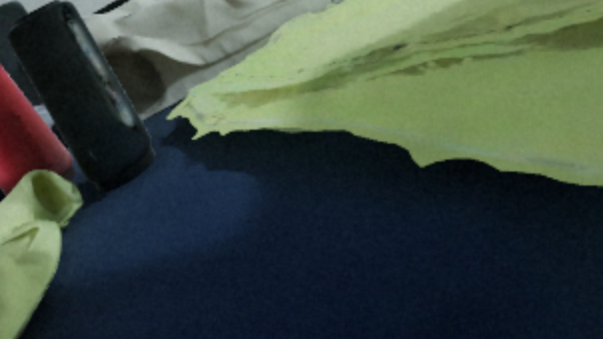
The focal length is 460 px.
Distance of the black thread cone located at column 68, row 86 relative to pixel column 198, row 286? Around 162 mm
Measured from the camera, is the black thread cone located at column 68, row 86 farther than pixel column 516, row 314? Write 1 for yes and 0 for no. 1
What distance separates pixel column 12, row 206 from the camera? Around 252 mm
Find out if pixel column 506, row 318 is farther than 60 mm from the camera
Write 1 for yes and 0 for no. 1
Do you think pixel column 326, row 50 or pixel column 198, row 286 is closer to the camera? Pixel column 198, row 286
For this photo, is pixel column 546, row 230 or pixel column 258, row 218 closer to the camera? Pixel column 546, row 230
